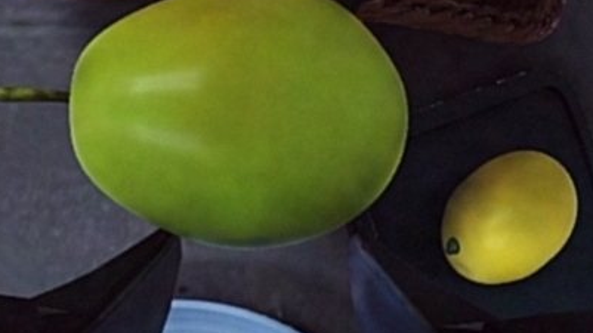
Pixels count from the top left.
### Does the green fruit fit in 11 centimeters of space side to side? (Y/N)
Y

### I want to know how far the yellow lemon is from the camera. I need it in centimeters.
18.5

